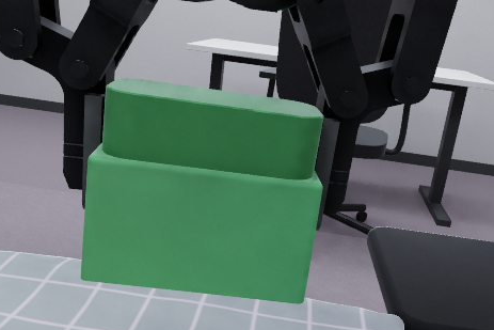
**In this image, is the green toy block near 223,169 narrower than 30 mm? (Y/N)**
N

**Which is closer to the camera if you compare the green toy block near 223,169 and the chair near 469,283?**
green toy block

